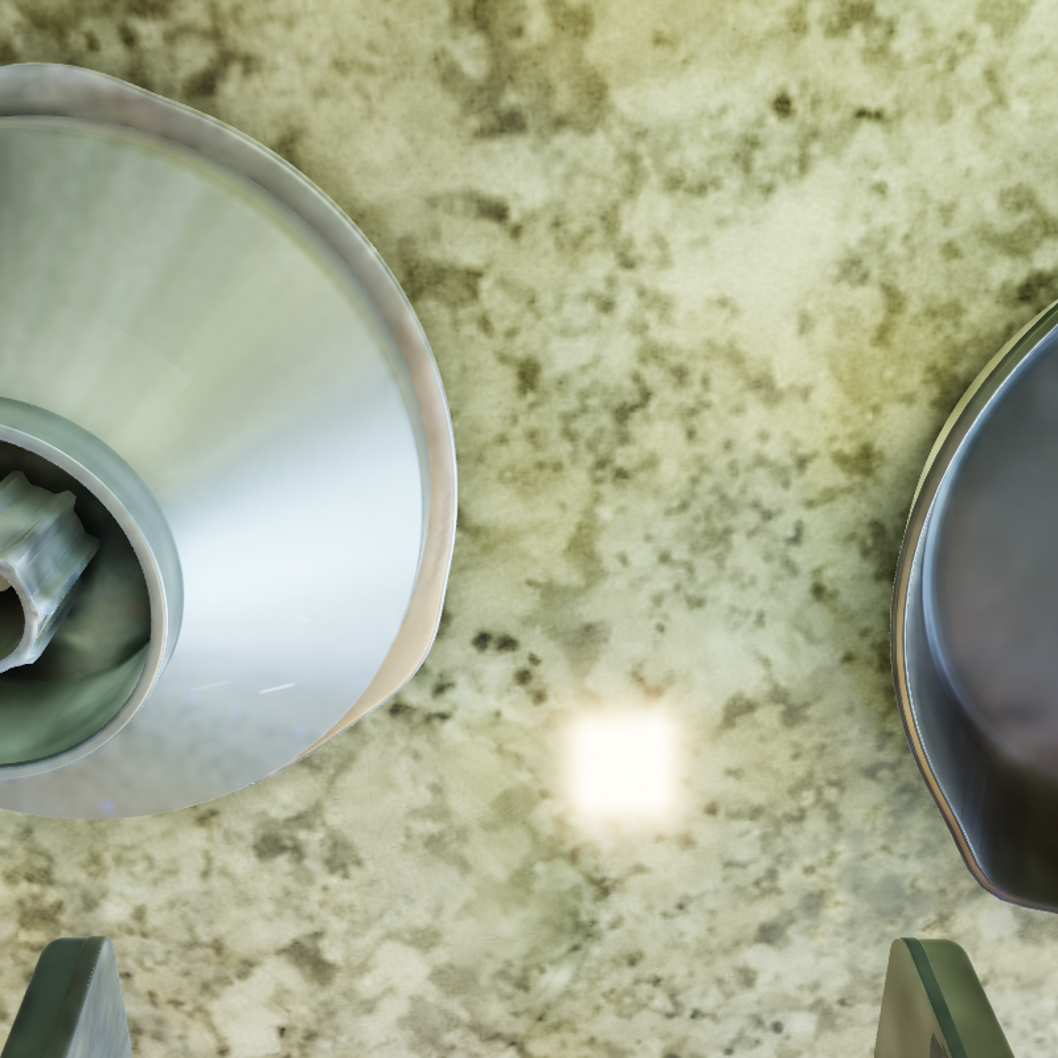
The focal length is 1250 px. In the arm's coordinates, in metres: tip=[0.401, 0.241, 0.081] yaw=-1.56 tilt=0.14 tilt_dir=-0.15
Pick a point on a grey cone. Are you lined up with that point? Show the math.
Grey cone: at (154, 587)
Spot straight below the gripper: (475, 535)
Error right in the picture ~ -0.046 m
Error up in the picture ~ 0.023 m (measured in the arm's xy plane; from this camera angle, the point appears below the landing spot)
Picture right, in the arm's axes = (cos(yaw), sin(yaw)) = (cos(-1.56), sin(-1.56)) = (0.011, -1.000)
Picture up, in the arm's axes = (-sin(yaw), cos(yaw)) = (1.000, 0.011)
Move = error right * picture right + error up * picture up = -0.046 * (0.011, -1.000) + 0.023 * (1.000, 0.011) = (0.022, 0.046) m
New position = tip + move = (0.401, 0.241) + (0.022, 0.046) = (0.423, 0.287) m
Distance to move = sqrt(0.022**2 + 0.046**2) = 0.051 m
Lined up (within 0.02 m)? 0.051 >= 0.02, so no
